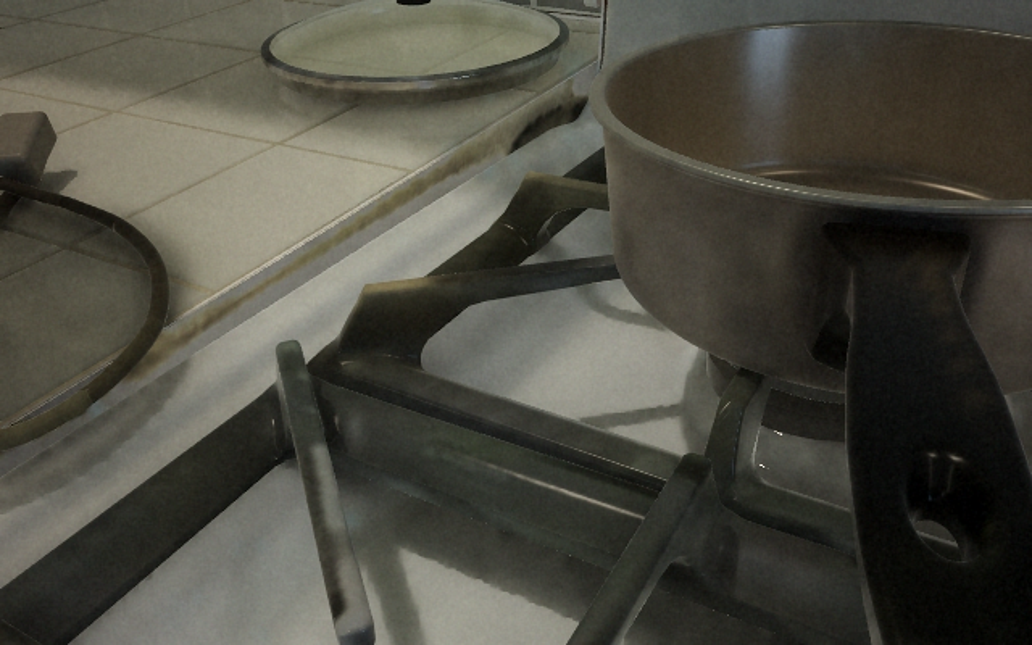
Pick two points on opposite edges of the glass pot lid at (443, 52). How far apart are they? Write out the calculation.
Real span ≈ 16.1 cm
Edges: (261, 52), (560, 52)
Span in the image = 560 − 261 = 299 px
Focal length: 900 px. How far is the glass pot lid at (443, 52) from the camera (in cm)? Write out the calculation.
Distance = focal length × real span ÷ span in the image = 900 × 16.1 ÷ 299 = 48.5 cm
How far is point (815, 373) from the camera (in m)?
0.211
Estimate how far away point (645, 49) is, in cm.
28.5
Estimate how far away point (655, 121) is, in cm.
29.7
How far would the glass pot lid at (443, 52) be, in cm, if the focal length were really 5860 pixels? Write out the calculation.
Distance = focal length × real span ÷ span in the image = 5860 × 16.1 ÷ 299 = 315.5 cm
